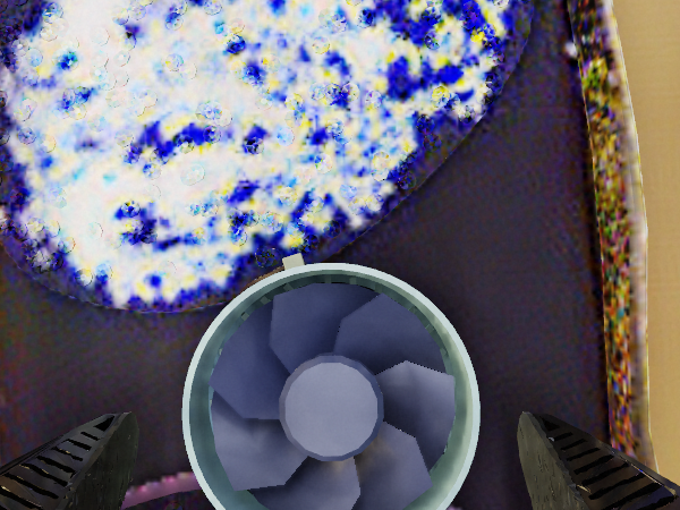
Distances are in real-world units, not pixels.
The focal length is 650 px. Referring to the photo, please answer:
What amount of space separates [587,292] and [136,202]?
0.115m

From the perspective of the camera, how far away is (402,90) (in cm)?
16.1

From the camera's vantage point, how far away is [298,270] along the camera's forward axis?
0.144 metres

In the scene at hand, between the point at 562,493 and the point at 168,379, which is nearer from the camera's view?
the point at 562,493

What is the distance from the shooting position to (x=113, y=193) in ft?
0.526

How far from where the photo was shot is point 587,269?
163mm

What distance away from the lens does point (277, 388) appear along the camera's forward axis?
151 millimetres

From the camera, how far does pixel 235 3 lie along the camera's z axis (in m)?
0.161

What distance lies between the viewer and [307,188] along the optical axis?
0.529ft

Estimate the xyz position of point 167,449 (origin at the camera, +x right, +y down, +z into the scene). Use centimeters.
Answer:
(-4.3, 4.9, 16.4)

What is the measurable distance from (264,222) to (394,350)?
4.5 cm

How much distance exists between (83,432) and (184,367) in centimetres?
3.9

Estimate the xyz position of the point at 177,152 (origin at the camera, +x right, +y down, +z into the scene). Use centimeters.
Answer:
(-4.0, -2.5, 16.0)

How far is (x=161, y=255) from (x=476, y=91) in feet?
0.292

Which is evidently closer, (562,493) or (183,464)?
(562,493)

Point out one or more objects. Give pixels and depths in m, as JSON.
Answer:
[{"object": "blue-grey fan rotor", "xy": [298, 418], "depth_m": 0.145}]

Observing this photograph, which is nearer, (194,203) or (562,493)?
(562,493)

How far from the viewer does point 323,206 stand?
0.532 feet
